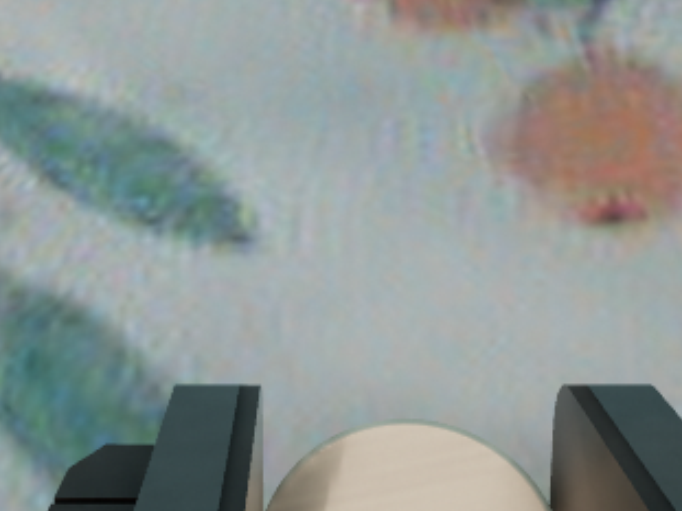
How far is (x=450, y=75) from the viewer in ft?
0.576

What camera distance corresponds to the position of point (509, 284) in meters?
0.161

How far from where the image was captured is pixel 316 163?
0.168 metres

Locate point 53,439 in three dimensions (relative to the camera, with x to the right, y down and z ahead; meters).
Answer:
(-0.032, 0.021, 0.149)

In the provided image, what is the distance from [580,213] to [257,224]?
0.040 meters

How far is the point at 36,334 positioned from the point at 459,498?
6.7 cm

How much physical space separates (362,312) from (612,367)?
30 millimetres

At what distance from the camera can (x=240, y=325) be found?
0.157m

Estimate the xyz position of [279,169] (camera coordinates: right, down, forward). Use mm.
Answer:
(-8, -11, 167)

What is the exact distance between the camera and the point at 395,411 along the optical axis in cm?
15.2

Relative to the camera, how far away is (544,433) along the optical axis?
152mm

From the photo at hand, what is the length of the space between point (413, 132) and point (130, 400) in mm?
50

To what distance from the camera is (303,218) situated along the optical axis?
0.537ft

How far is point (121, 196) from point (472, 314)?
45 millimetres

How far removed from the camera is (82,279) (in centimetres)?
15.9

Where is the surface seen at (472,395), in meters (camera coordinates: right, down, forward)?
(0.015, 0.016, 0.154)

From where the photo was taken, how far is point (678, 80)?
176 millimetres
